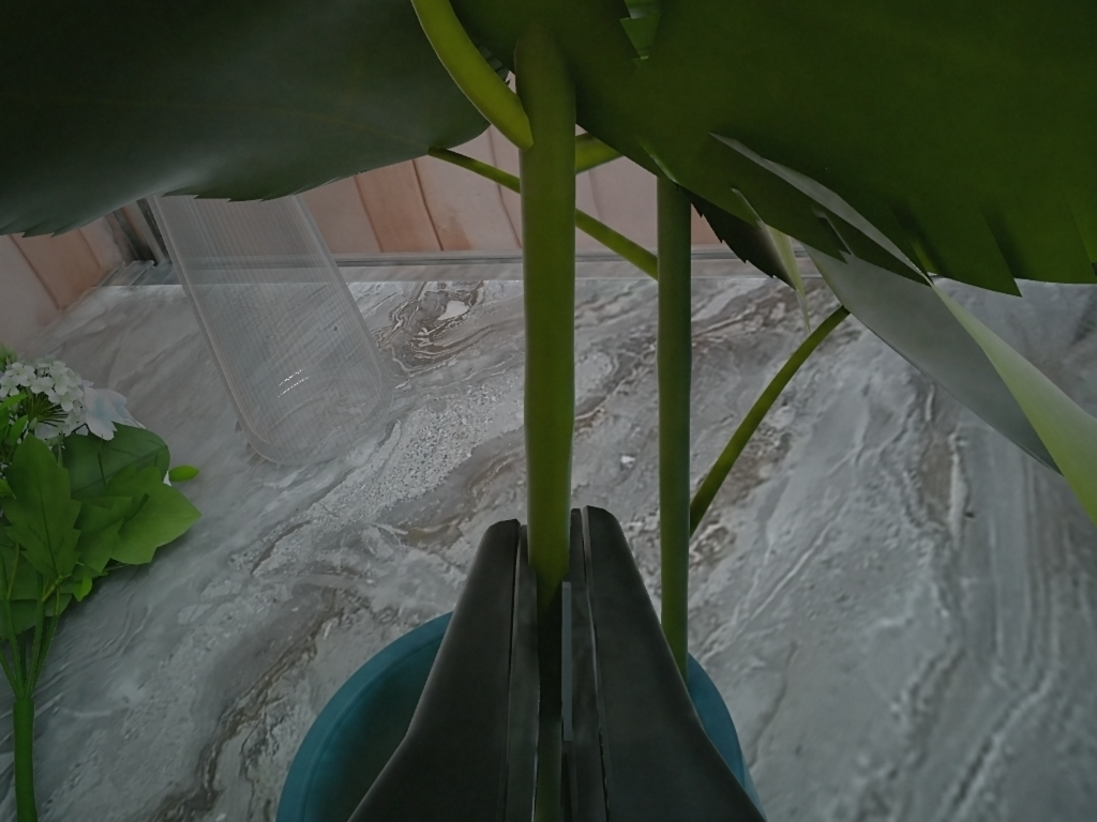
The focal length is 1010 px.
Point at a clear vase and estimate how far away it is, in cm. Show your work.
Pixel: (309, 325)
Edge pixels: (204, 343), (344, 281)
Size in the image = √((344 − 204)² + (343 − 281)²) = 153 px
True size ≈ 7.8 cm
Depth = focal length × true size / size in the image = 1010 × 7.8 / 153 = 51.5 cm
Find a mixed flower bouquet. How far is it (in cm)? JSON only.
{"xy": [70, 508], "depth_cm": 47.0}
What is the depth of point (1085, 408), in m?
0.477
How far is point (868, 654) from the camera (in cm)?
39.8
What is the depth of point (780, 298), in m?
0.587
